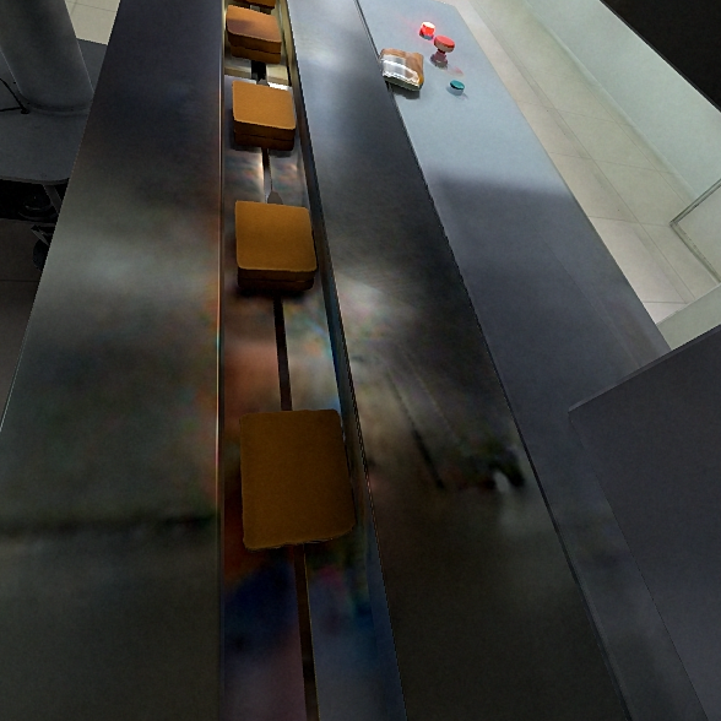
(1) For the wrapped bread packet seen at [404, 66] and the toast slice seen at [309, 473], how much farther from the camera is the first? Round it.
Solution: 35 cm, approximately.
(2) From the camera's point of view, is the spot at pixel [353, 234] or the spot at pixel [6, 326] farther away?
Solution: The farther one is the spot at pixel [6, 326].
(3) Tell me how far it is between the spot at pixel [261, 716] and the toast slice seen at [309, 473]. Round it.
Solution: The distance is about 13 cm.
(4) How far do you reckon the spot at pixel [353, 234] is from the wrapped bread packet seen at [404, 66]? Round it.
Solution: My estimate is 42 cm.
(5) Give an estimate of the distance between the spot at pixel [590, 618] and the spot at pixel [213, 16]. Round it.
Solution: It's about 76 cm.
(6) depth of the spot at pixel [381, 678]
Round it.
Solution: Depth: 22 cm.
